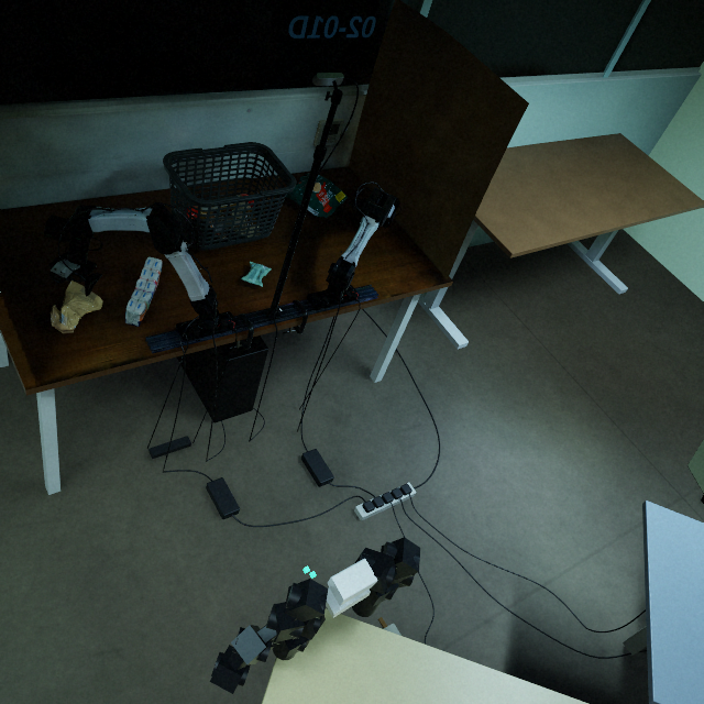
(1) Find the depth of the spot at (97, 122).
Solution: Approximately 8.1 ft
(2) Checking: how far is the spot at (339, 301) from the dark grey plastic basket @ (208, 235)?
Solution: Approximately 1.8 ft
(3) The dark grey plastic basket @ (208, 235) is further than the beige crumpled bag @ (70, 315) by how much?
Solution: Approximately 1.5 ft
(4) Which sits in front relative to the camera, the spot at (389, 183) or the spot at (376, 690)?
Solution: The spot at (376, 690)
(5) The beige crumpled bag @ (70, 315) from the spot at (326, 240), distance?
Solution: Approximately 3.5 ft
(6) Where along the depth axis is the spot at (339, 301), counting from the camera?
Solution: Approximately 8.6 ft
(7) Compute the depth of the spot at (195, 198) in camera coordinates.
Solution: Approximately 7.9 ft
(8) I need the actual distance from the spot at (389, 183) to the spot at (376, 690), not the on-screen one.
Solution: Approximately 6.7 ft
